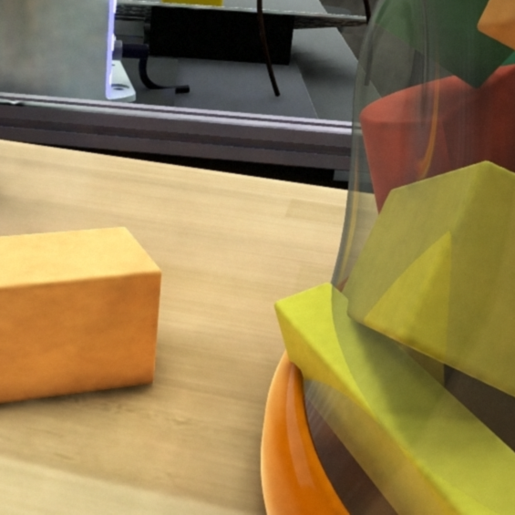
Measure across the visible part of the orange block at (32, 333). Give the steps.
True size ≈ 5.2 cm
Opposite edges: (25, 234), (38, 398)
Size in pixels = √((38 − 25)² + (398 − 234)²) = 165 px
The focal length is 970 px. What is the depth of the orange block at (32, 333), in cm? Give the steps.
Distance from the camera = focal length × true size ÷ size in pixels = 970 × 5.2 ÷ 165 = 30.6 cm
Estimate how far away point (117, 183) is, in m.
0.480
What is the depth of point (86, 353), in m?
0.296
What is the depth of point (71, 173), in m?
0.490
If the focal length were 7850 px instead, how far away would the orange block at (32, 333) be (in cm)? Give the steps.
Distance from the camera = focal length × true size ÷ size in pixels = 7850 × 5.2 ÷ 165 = 247.4 cm
